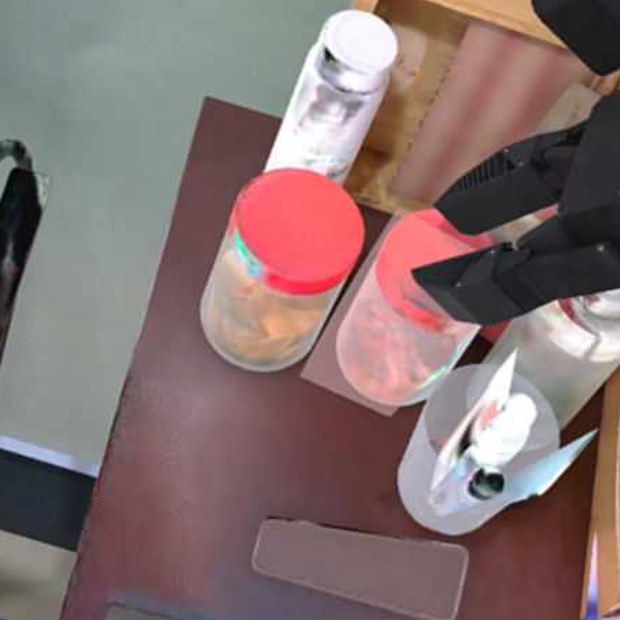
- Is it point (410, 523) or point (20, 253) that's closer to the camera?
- point (410, 523)
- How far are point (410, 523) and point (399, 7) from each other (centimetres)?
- 29.3 cm
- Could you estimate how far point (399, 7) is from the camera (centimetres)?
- 90.9 cm
